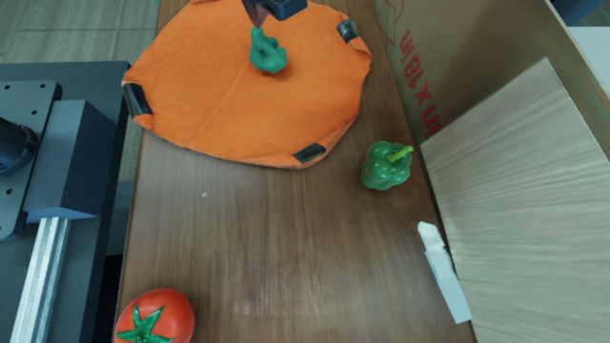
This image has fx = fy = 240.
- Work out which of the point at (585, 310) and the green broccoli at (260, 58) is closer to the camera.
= point at (585, 310)
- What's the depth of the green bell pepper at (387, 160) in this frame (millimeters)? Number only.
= 244
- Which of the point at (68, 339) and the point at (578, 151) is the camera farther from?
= point at (68, 339)
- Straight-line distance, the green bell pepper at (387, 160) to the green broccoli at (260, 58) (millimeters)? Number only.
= 212
